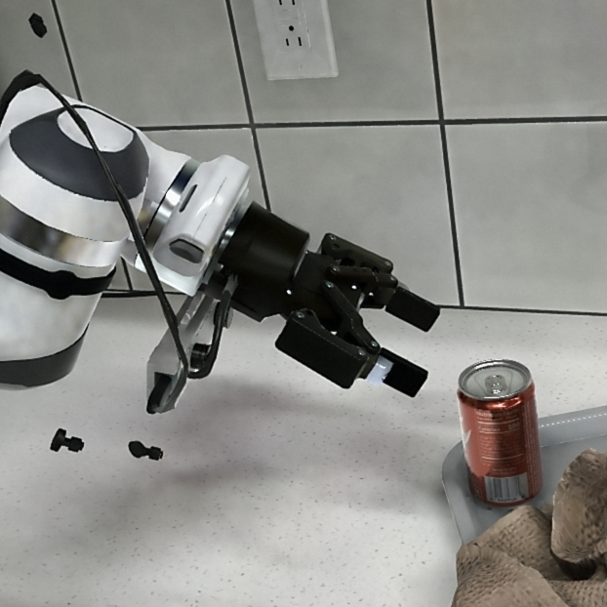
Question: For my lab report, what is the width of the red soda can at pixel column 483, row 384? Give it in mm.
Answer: 57

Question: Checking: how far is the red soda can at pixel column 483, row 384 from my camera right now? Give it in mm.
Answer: 796

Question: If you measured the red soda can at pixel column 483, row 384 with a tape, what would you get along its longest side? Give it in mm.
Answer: 113

